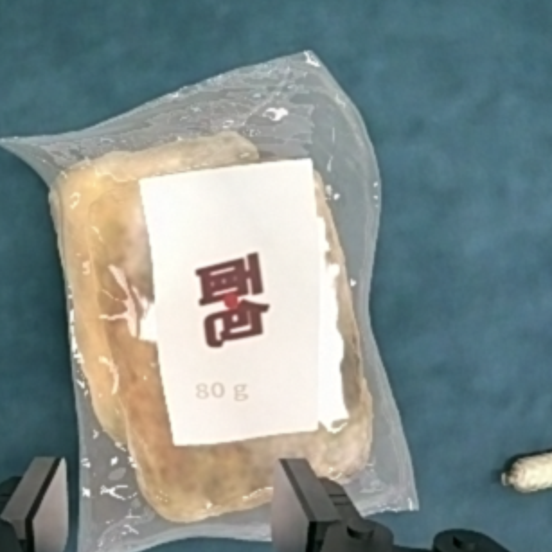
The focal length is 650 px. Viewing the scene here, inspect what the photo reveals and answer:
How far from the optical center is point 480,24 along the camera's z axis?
240mm

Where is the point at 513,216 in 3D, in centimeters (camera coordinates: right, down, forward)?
(9.1, -2.4, 23.8)

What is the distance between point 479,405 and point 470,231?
0.207ft

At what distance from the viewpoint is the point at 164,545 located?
210 millimetres

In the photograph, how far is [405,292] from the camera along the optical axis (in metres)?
0.228

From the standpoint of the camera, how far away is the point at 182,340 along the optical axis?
164mm

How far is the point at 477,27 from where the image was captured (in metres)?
0.240

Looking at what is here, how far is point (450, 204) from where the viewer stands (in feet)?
0.765

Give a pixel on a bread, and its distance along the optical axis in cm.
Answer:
(225, 225), 16.8 cm

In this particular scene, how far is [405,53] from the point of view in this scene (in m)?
0.233

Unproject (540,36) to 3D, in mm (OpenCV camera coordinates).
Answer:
(112, -99, 245)

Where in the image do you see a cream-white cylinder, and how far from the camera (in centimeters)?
[542, 477], 22.2 centimeters

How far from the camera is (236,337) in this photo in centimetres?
16.7
